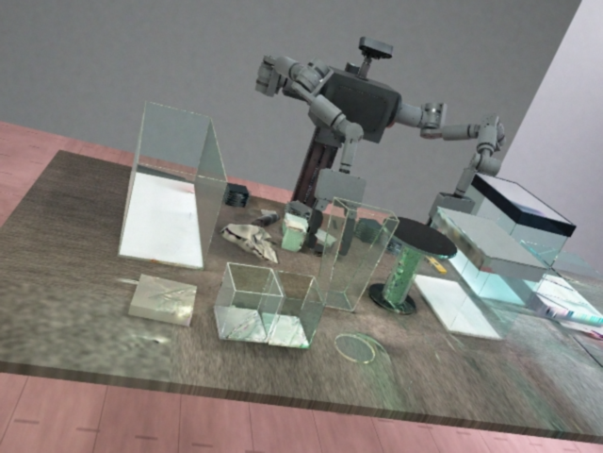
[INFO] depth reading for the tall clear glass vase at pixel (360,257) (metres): 1.6
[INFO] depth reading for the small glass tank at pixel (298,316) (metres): 1.4
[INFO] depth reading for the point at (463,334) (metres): 1.8
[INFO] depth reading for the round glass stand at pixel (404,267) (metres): 1.8
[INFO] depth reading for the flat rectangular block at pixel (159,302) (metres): 1.4
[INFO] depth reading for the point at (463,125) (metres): 2.4
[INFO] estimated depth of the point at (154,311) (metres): 1.3
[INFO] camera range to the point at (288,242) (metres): 1.9
